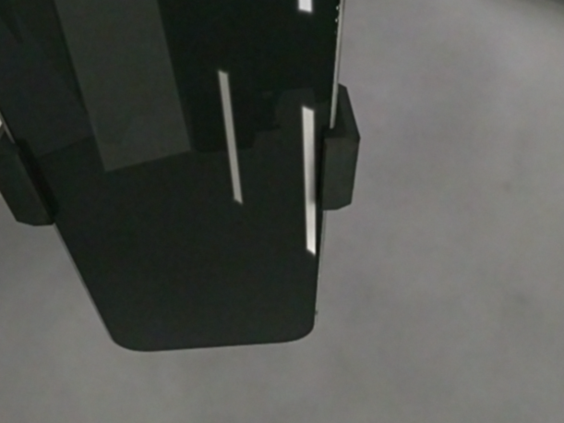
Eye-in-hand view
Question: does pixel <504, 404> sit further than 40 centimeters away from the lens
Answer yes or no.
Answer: no

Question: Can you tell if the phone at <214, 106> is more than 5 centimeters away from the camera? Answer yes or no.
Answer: yes

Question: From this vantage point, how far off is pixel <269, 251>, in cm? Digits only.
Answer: 14.0

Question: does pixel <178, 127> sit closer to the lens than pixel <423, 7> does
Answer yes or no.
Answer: yes

